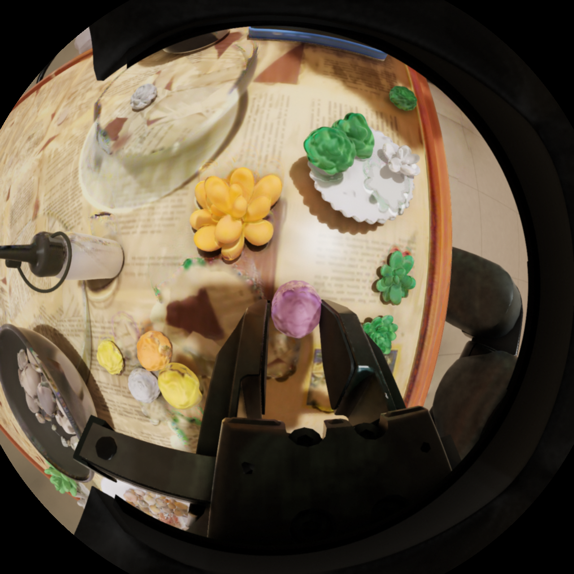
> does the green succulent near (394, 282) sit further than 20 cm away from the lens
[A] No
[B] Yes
A
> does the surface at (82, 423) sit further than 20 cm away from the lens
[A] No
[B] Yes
A
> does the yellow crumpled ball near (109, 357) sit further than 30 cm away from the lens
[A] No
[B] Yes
A
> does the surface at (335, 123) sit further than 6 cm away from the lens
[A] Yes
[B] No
A
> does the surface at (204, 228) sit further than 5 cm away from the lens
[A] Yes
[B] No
A
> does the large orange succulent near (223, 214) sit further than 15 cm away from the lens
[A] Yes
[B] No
B
